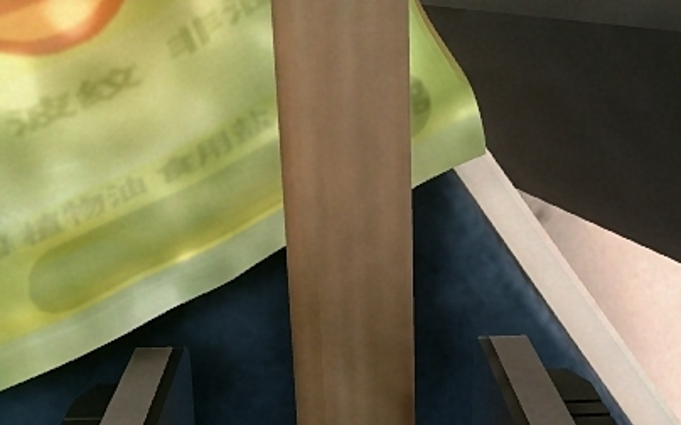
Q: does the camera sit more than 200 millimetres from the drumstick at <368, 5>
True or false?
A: False.
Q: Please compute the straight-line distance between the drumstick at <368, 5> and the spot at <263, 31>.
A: 18 millimetres.
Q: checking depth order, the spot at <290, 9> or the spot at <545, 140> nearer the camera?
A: The spot at <290, 9>.
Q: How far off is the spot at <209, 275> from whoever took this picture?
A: 152 millimetres.
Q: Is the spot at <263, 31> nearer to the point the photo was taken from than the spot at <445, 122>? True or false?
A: True.
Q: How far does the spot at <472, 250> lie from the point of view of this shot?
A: 173 millimetres.
